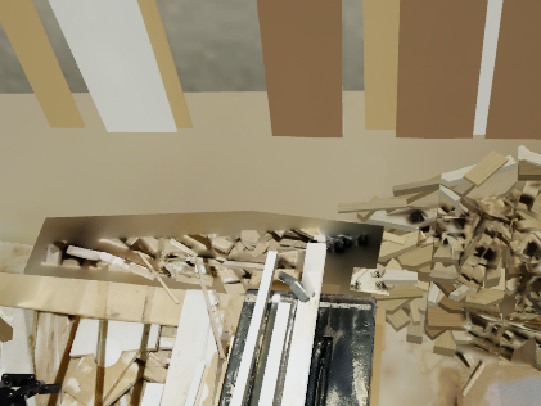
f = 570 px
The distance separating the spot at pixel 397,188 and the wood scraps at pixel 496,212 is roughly 38 cm.
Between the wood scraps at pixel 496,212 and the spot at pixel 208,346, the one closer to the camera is the spot at pixel 208,346.
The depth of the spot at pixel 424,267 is 216 cm.
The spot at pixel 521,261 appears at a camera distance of 213 cm.
